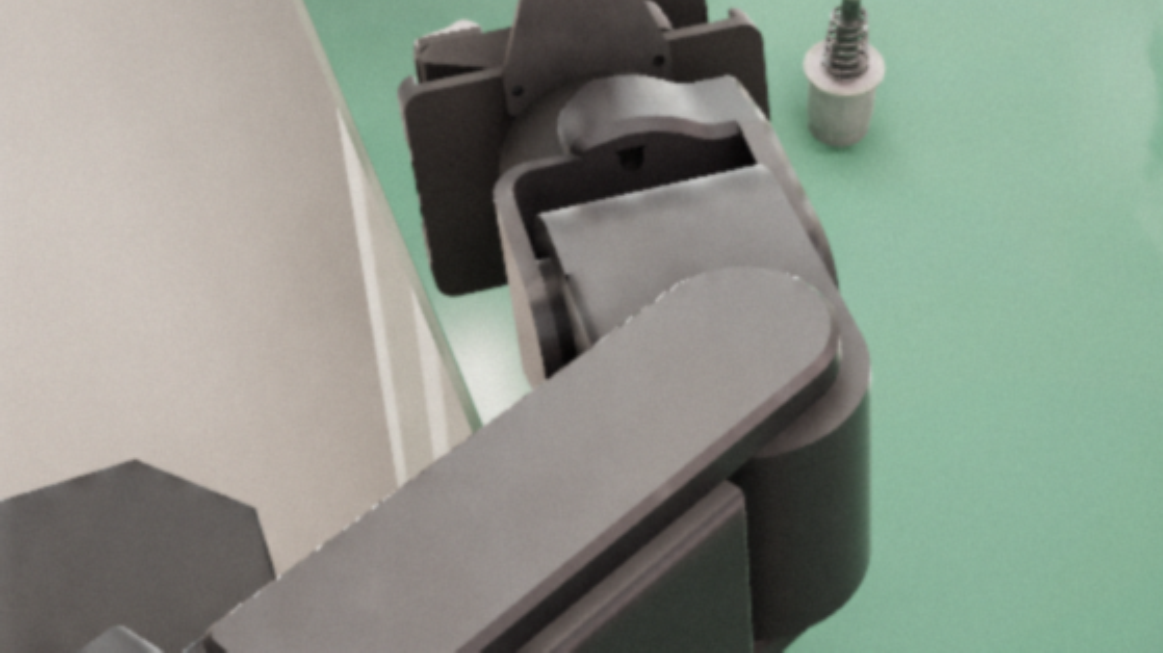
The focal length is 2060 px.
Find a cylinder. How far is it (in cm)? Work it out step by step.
Position in the image: (843, 109)
Endpoints: (807, 90), (875, 99)
Size in pixels = √((875 − 807)² + (99 − 90)²) = 69 px
True size ≈ 2.6 cm
Depth = focal length × true size ÷ size in pixels = 2060 × 2.6 ÷ 69 = 77.6 cm
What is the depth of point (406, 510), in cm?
40.3
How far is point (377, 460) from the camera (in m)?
1.575
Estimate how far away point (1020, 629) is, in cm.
66.0
